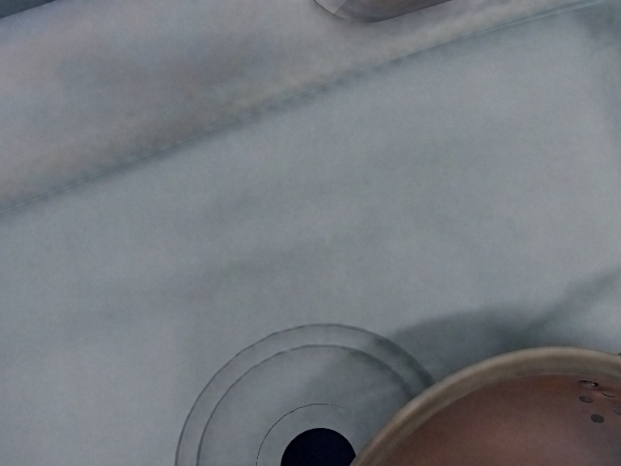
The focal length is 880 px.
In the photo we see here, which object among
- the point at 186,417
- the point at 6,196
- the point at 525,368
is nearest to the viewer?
the point at 6,196

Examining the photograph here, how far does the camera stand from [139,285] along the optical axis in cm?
18.7

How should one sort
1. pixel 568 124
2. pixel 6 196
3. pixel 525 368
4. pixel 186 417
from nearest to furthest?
pixel 6 196 → pixel 525 368 → pixel 186 417 → pixel 568 124

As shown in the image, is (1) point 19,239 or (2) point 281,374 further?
(2) point 281,374

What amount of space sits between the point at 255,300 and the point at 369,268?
0.090ft

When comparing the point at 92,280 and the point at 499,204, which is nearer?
the point at 92,280

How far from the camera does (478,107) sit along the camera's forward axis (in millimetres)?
206

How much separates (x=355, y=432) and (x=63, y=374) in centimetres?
6.9

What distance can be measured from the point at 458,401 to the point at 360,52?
8.3 cm

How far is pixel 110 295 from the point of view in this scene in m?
0.18

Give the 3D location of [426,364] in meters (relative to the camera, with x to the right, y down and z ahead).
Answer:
(0.027, 0.031, 0.207)

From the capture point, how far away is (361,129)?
198mm

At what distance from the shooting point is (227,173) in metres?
0.19

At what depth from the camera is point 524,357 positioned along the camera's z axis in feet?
0.55

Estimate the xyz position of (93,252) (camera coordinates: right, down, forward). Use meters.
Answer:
(-0.045, 0.004, 0.184)

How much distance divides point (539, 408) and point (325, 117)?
8.0 cm

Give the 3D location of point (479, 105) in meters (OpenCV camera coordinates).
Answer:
(0.039, -0.030, 0.206)

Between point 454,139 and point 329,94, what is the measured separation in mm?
32

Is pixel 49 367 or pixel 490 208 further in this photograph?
pixel 490 208

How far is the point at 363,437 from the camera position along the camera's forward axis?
8.19 inches

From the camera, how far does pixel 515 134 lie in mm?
209

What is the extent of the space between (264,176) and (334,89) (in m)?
0.03

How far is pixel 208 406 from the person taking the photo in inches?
7.68
